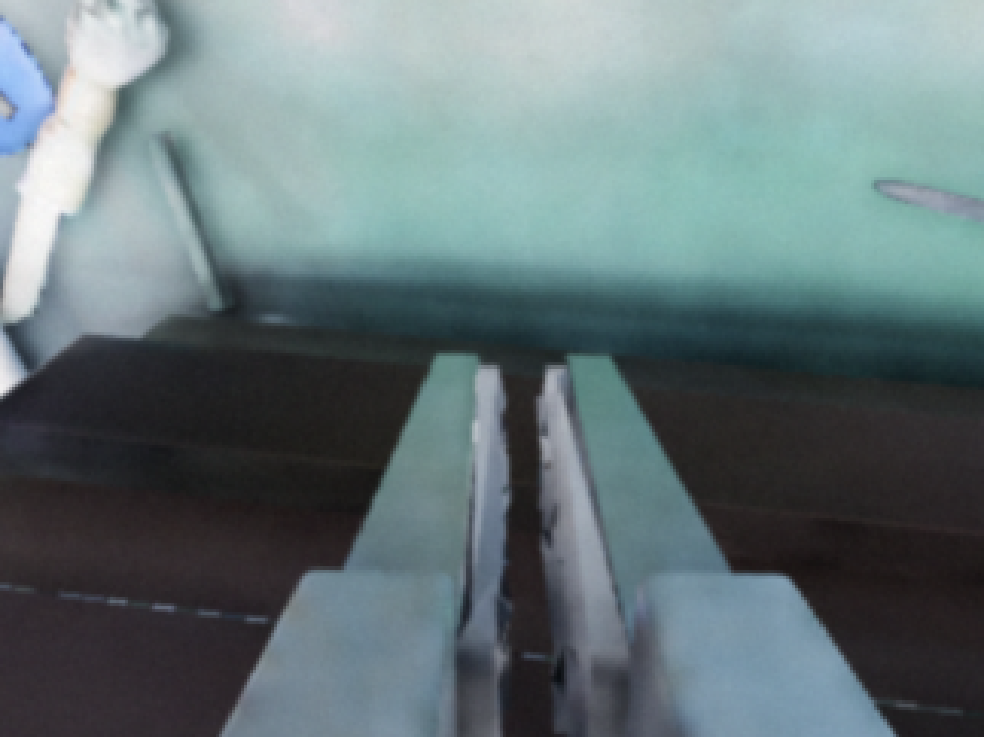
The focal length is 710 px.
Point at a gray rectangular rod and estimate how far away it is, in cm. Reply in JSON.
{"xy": [214, 290], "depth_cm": 21.1}
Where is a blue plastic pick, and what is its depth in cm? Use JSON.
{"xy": [7, 59], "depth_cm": 18.8}
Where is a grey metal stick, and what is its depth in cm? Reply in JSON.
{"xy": [945, 202], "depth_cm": 17.4}
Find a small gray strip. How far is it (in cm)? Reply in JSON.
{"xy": [7, 105], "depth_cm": 19.2}
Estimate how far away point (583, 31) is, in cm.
16.8
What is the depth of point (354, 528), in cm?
14.0
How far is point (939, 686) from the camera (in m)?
0.11
